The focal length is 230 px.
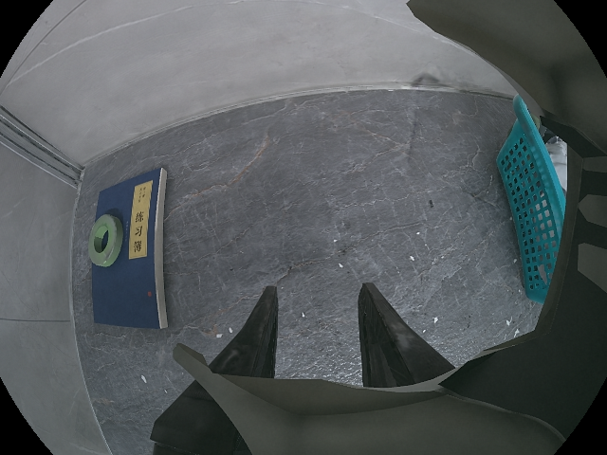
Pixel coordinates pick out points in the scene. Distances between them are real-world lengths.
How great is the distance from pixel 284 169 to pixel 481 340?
293mm

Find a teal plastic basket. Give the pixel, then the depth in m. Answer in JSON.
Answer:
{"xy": [524, 122], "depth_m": 0.137}

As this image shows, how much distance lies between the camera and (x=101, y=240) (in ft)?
0.721

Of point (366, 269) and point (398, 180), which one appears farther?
point (398, 180)

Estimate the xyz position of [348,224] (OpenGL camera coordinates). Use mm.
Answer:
(44, 3, -225)

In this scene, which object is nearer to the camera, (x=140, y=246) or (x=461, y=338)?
(x=461, y=338)

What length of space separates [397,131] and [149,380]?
0.424 metres

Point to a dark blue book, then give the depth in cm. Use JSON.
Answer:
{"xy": [127, 277], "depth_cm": 20.8}

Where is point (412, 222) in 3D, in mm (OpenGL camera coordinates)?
(111, 5, -222)

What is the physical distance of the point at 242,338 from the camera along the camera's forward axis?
0.068 m

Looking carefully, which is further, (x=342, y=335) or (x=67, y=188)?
(x=67, y=188)

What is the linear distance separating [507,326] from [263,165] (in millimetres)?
347

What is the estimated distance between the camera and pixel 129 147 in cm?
27.4

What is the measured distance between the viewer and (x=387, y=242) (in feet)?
0.716

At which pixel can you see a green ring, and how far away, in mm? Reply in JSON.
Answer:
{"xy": [110, 248], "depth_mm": 203}

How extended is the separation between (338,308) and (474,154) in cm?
26.2

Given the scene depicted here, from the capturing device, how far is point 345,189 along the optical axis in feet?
0.769

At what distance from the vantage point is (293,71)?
0.265 metres

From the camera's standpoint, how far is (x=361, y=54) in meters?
0.245

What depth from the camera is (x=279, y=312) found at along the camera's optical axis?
0.680ft
